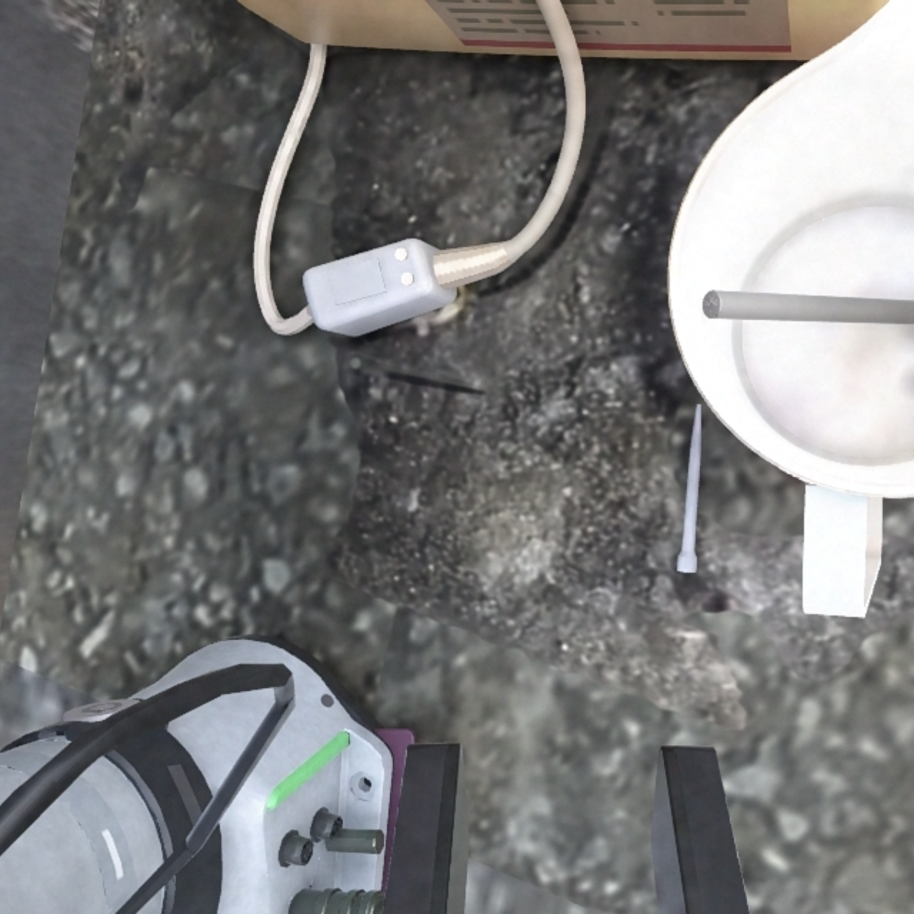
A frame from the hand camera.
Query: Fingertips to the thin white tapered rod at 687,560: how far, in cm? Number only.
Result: 36.5
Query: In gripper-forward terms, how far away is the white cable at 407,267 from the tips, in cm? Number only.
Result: 38.2
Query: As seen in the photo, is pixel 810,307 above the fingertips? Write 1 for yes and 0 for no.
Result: 1
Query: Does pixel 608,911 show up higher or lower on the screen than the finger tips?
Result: lower
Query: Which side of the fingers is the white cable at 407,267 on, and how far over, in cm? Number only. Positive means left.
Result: 7.0
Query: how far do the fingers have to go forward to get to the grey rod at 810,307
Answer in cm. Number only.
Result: 23.9
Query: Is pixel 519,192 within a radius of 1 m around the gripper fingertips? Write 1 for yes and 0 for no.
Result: 1
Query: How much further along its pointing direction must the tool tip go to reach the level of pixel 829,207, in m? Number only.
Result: 0.331
